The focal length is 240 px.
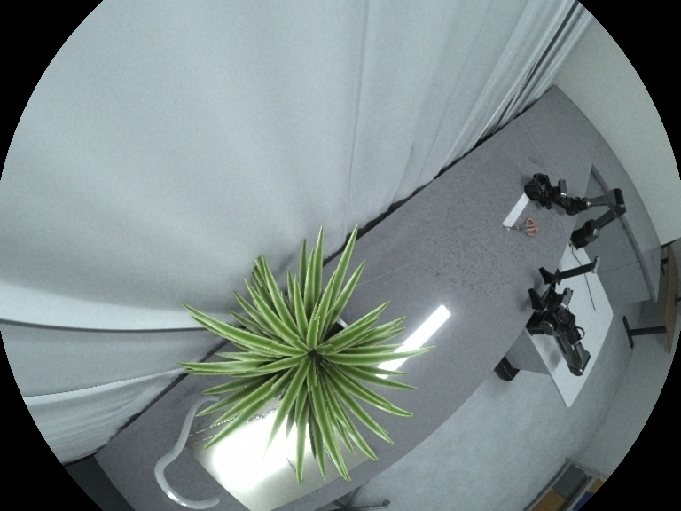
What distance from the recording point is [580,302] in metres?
0.767

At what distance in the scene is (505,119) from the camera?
3.030ft

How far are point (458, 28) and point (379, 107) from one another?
0.679 feet

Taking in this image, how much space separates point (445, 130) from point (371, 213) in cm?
35.9

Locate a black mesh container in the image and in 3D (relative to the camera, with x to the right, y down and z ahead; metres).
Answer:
(529,191), at (0.788, -0.268, 0.758)

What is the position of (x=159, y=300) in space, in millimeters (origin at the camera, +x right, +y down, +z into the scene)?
(-264, 65, 276)

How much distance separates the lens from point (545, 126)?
3.051ft

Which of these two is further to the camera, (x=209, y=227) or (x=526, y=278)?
(x=526, y=278)

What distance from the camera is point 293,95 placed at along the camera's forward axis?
0.177 metres

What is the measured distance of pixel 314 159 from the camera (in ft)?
0.936

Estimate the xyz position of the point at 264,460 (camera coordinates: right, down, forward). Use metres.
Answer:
(-0.241, 0.652, 0.539)

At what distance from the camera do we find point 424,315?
668mm

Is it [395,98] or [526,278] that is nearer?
[395,98]

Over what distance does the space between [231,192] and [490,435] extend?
86.85 inches

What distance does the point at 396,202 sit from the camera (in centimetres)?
86.6

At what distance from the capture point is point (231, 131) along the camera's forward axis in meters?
0.168

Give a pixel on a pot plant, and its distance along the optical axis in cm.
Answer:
[309, 353], 51.7 cm

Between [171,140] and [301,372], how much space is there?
431 millimetres

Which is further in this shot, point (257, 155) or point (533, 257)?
point (533, 257)
